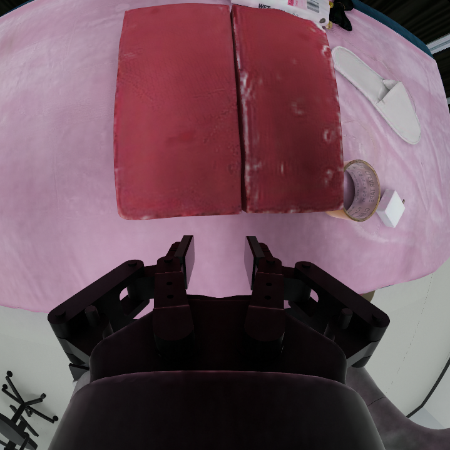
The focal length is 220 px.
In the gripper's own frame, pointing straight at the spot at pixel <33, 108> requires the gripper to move up.
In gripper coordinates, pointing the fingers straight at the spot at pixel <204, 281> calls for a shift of 22 mm left and 111 mm down.
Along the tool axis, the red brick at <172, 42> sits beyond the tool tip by 70 mm.
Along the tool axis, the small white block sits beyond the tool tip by 168 mm.
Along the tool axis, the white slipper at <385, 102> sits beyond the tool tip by 215 mm.
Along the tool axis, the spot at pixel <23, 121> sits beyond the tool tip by 144 mm.
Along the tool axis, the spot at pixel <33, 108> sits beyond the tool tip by 149 mm.
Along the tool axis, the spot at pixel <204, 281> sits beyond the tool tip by 135 mm.
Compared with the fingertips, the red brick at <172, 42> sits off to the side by 46 mm left.
